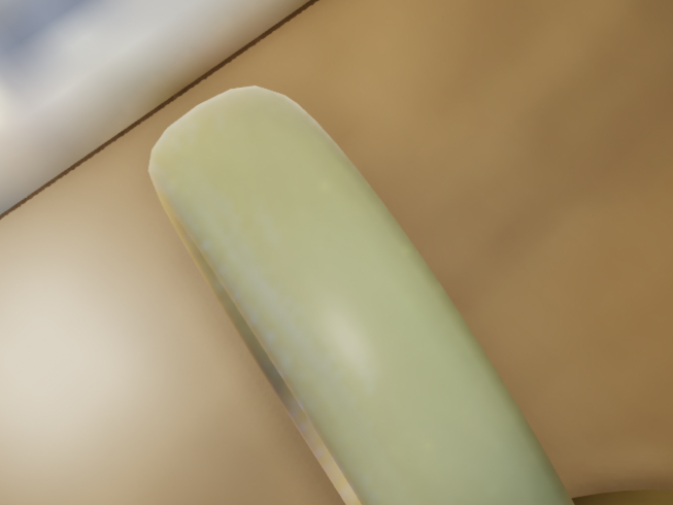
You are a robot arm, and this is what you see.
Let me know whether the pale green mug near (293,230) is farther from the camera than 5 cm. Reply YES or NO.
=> YES
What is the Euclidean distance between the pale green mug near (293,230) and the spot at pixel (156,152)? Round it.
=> approx. 2 cm
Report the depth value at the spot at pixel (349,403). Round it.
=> approx. 9 cm
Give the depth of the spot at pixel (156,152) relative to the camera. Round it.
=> approx. 11 cm
